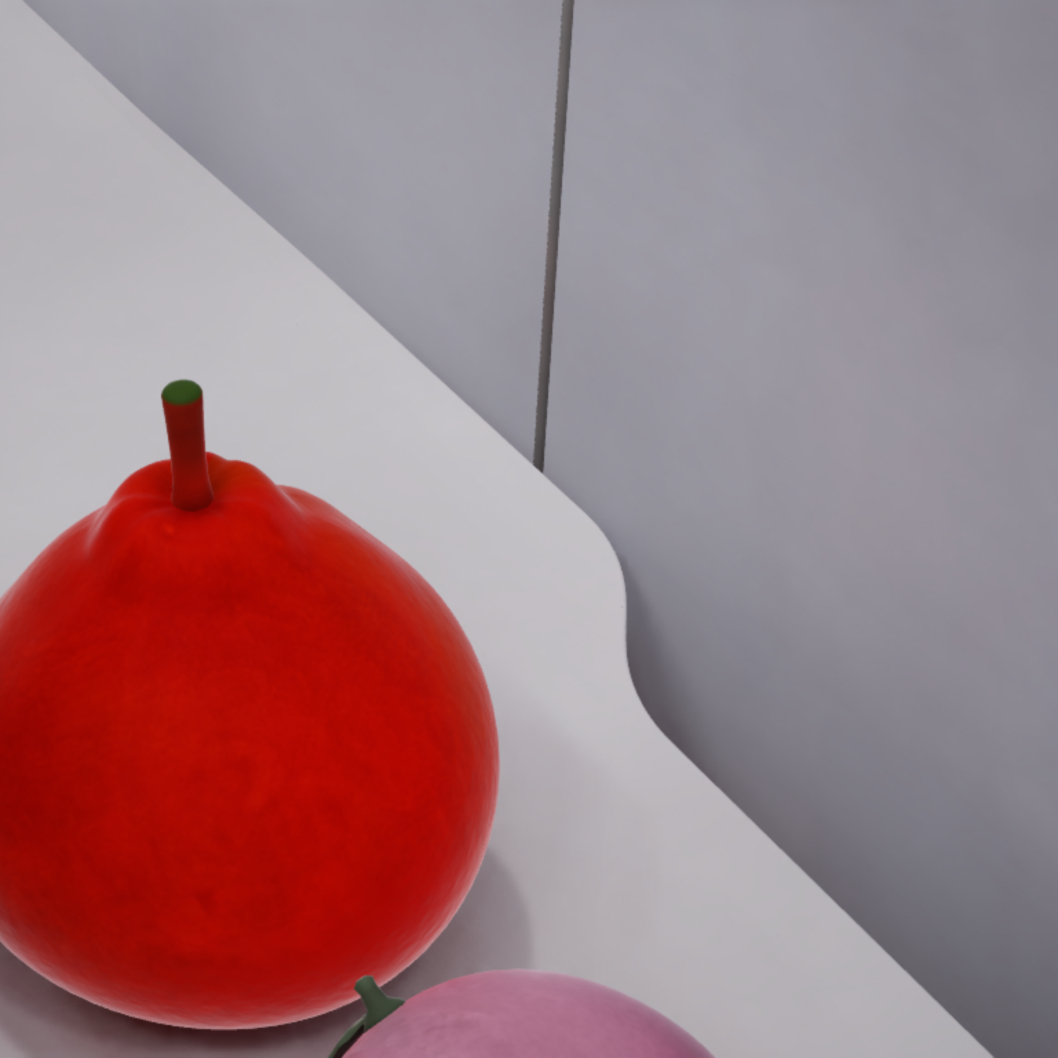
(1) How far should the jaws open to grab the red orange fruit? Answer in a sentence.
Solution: The estimated width of the red orange fruit is 0.082 meters.
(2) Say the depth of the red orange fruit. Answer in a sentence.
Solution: The distance between the camera and the red orange fruit comes out to 0.471 meters.
